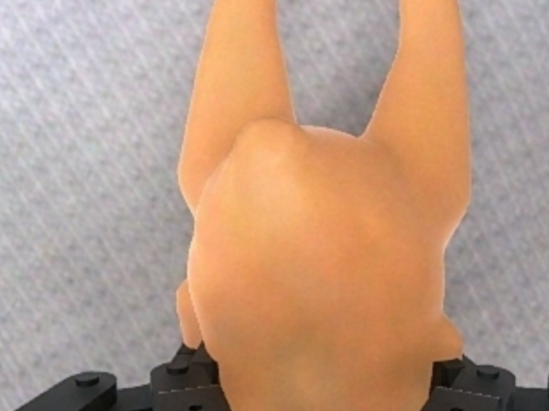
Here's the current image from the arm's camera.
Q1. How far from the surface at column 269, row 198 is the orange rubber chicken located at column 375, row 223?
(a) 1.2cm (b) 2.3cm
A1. b

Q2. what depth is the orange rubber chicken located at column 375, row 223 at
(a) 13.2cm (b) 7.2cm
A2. a

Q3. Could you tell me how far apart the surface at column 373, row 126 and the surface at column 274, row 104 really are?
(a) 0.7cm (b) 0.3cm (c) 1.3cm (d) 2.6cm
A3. d

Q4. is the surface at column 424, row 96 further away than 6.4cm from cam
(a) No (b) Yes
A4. b

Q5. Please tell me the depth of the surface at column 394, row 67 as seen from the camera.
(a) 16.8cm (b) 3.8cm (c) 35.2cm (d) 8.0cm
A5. a

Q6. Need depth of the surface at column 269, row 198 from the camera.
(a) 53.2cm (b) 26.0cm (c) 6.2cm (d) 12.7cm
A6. d

